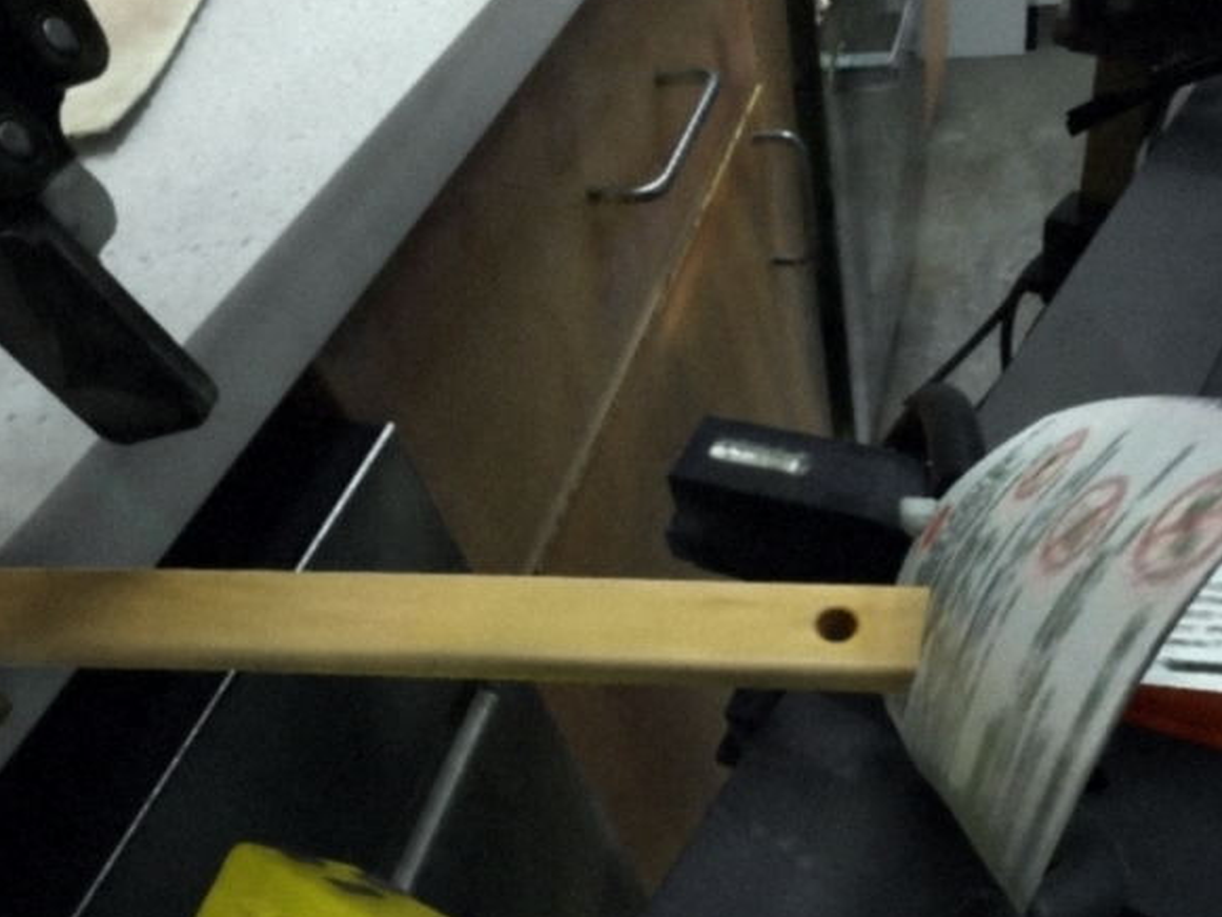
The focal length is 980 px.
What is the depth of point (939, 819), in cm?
17.8
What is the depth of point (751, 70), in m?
0.653
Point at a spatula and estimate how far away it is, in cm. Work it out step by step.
Position in the image: (310, 610)
Opposite edges: (400, 675), (404, 574)
Apparent span = sqrt((404 - 400)^2 + (675 - 574)^2) = 101 px
Actual span: about 1.5 cm
Distance from the camera = focal length * actual span / apparent span = 980 * 1.5 / 101 = 14.6 cm
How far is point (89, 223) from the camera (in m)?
0.140
